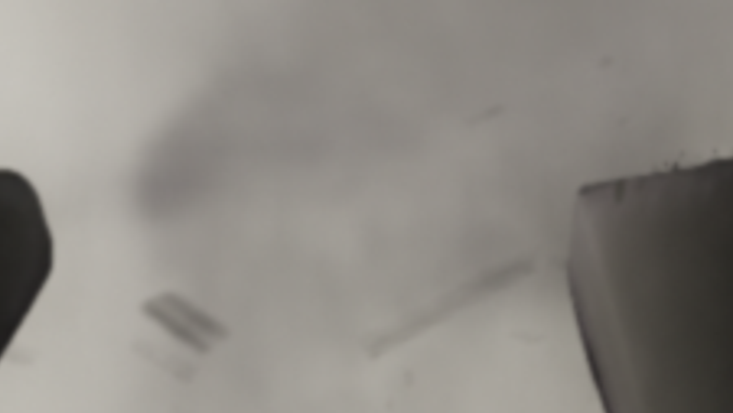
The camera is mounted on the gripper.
i need the depth for the surface at (705, 186)
A rough figure will do. Spell it out.
Two inches
Which is farther out, the surface at (653, 304) or the surface at (4, 339)?
The surface at (4, 339)
Guess how far the surface at (623, 411) is from the lens. A rough figure will do. Spell it out.
Three inches
Is the distance from the camera to the surface at (627, 362) greater than the distance to the surface at (731, 203)? Answer yes or no.
Yes
Is the surface at (633, 278) more than 1.1 inches from where the picture was taken? Answer yes or no.
Yes
